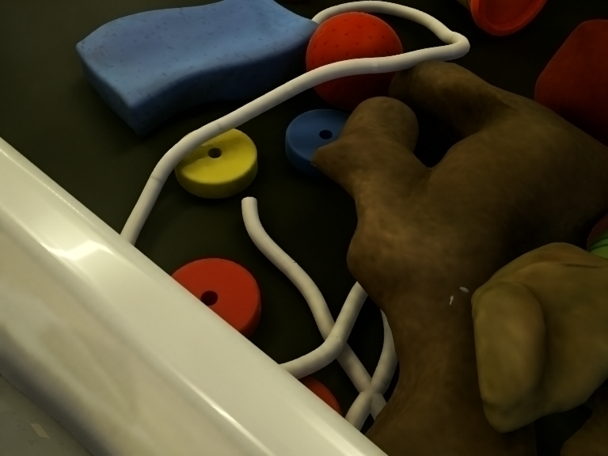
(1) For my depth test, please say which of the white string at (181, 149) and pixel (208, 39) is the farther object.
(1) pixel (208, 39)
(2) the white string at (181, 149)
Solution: (1) pixel (208, 39)
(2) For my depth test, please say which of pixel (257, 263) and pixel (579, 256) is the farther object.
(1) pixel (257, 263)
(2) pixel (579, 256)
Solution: (1) pixel (257, 263)
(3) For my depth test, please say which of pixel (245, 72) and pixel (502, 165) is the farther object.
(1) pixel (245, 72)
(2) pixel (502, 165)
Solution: (1) pixel (245, 72)
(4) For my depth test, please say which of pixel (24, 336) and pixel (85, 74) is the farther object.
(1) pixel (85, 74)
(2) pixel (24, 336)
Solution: (1) pixel (85, 74)
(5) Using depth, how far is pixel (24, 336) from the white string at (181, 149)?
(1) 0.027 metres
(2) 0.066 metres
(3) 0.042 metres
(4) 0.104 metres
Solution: (4) 0.104 metres
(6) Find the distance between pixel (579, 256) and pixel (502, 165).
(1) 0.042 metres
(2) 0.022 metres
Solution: (1) 0.042 metres
